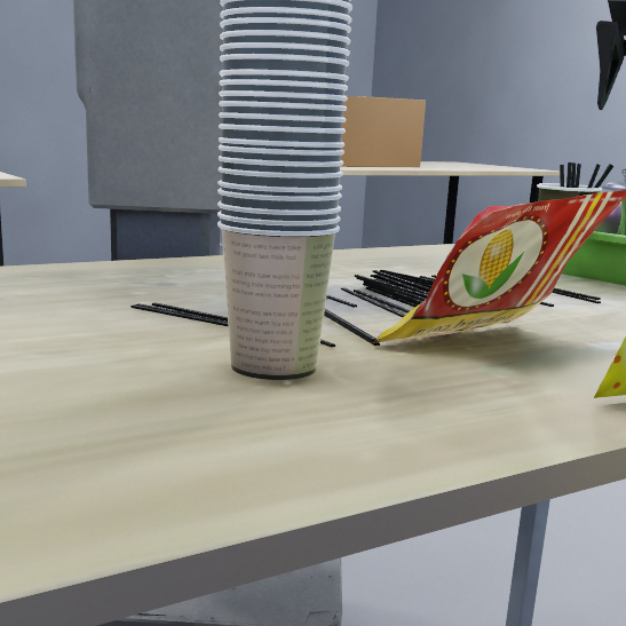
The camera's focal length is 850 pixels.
**Estimate how far from the lens the red snack bag near 496,263 is. In cm, please.**
58.3

**Estimate the extra distance from the camera to the surface at 192,69 compared with the surface at 326,39. In cm, please.**
51.8

**what is distance of the surface at 181,66 to the camera
In cm, please.**
98.6

